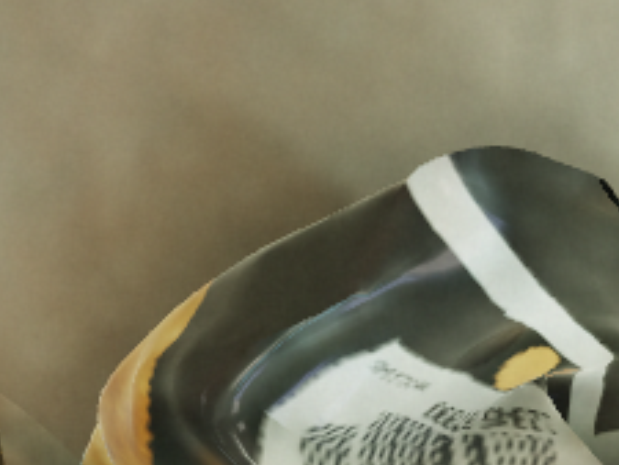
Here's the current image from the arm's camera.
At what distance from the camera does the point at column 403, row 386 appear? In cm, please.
Roughly 6.7 cm.
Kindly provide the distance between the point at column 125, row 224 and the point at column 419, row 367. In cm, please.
Roughly 5.2 cm.
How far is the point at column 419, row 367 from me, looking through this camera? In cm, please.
Roughly 6.5 cm.
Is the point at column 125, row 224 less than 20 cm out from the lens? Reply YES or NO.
YES.
